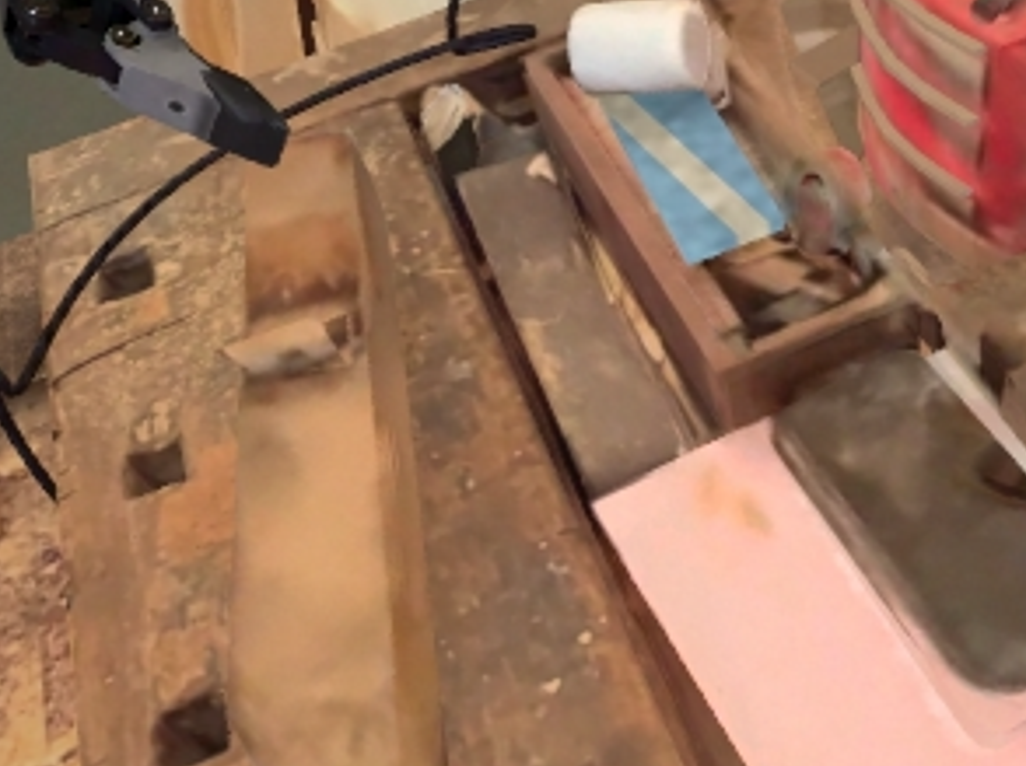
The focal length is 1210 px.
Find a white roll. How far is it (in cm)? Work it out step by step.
Location: (632, 40)
Endpoints: (567, 52), (710, 40)
Span in the image = sqrt((710 - 567)^2 + (52 - 40)^2) = 144 px
Real span ≈ 8.3 cm
Distance from the camera = focal length * real span / span in the image = 1210 * 8.3 / 144 = 69.7 cm
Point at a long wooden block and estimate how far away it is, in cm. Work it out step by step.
Location: (341, 575)
Endpoints: (235, 510), (416, 490)
Span in the image = sqrt((416 - 235)^2 + (510 - 490)^2) = 182 px
Real span ≈ 7.8 cm
Distance from the camera = focal length * real span / span in the image = 1210 * 7.8 / 182 = 51.9 cm
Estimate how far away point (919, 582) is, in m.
0.50
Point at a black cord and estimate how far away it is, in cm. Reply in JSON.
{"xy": [463, 50], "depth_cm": 75.0}
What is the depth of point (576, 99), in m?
0.75
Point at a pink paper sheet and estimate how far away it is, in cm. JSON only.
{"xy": [702, 543], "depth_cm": 53.8}
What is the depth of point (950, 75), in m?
0.52
